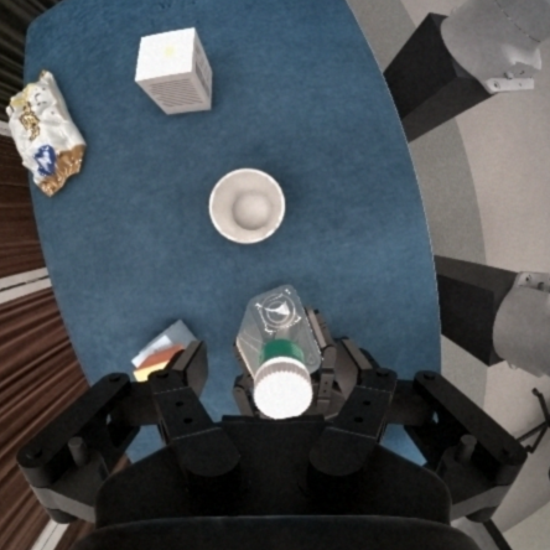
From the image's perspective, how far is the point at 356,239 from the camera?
379mm

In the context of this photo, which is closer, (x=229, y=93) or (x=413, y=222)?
(x=229, y=93)

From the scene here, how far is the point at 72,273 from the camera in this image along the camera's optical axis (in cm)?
37.9

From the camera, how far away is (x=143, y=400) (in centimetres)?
9.4

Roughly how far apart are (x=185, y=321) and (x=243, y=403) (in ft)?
0.55

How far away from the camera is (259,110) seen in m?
0.35

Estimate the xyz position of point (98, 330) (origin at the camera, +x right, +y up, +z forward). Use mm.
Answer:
(-272, -83, 393)

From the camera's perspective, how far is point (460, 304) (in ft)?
1.67

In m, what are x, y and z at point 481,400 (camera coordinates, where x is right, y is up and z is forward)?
(1.171, -0.685, 1.268)

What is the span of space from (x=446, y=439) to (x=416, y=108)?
2.098 ft

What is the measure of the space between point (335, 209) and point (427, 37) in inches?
15.86

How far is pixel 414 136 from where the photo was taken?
74.0 centimetres

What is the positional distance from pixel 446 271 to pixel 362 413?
2.084ft

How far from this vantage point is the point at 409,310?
396 millimetres

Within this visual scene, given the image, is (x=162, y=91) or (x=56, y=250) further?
(x=56, y=250)

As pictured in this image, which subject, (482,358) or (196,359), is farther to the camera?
(482,358)

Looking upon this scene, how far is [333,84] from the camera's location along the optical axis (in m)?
0.35
